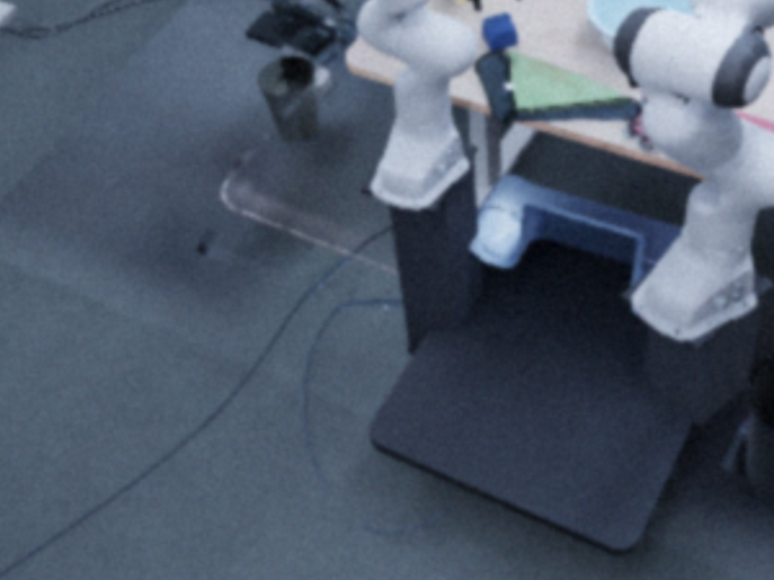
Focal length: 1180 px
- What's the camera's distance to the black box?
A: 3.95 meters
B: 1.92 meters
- A
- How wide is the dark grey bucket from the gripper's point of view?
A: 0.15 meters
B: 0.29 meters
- A
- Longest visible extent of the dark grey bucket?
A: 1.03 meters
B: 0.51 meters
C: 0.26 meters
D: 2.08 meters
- C
